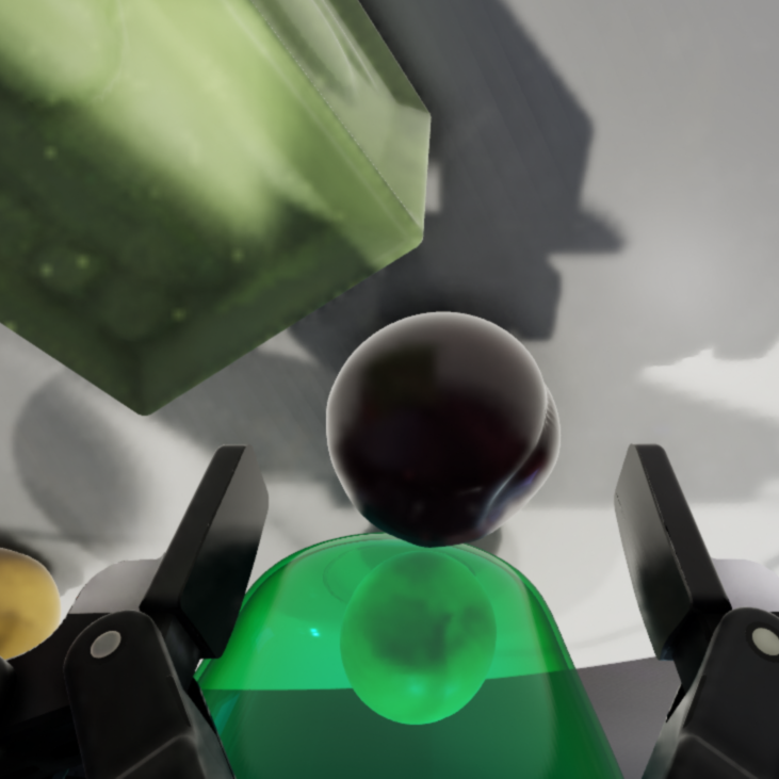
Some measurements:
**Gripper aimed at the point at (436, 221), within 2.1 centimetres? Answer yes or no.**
no

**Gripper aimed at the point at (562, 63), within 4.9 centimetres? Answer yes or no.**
no

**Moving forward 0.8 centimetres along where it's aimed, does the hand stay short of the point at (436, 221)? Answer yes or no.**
yes

